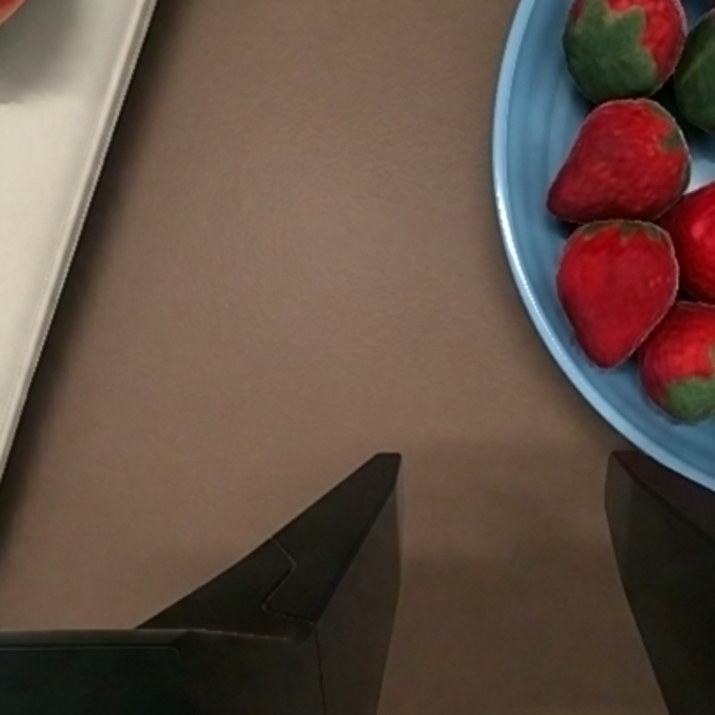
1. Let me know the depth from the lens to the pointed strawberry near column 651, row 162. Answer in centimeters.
16.6 cm
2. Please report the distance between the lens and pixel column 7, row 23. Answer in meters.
0.239 m
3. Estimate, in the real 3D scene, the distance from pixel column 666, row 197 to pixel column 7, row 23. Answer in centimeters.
21.0 cm
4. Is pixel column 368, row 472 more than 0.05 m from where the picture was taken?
Yes
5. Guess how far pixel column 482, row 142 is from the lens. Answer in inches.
8.3 in
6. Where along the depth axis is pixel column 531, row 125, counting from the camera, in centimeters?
19.0 cm
